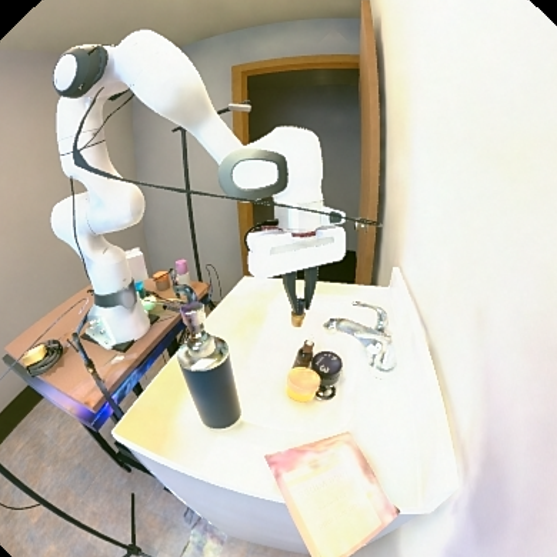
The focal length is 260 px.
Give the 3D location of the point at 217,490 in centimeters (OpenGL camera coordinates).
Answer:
(-9.5, -31.8, -29.7)

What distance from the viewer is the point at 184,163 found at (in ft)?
4.302

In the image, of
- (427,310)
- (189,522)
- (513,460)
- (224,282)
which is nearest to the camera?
(513,460)

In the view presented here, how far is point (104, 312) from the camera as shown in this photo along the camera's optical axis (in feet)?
1.827

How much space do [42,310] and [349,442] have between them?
6.820 ft

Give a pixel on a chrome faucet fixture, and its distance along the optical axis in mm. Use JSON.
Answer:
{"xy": [383, 357], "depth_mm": 399}

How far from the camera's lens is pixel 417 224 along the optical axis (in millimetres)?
508

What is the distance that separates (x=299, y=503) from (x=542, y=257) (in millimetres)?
324

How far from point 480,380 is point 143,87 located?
0.601 m

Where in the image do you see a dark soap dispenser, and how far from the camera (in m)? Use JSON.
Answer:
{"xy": [204, 377], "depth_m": 0.273}

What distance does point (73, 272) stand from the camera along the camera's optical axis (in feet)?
5.322

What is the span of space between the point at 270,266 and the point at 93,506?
1.413 m

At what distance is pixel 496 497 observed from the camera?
0.104 meters

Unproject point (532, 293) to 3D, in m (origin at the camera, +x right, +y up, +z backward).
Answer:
(0.198, -0.008, -0.137)

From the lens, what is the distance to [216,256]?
2315 mm

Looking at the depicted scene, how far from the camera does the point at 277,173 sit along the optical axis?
0.385m

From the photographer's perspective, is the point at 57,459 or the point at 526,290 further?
the point at 57,459

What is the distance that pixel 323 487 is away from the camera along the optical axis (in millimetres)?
221

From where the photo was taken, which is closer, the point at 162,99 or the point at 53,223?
the point at 162,99
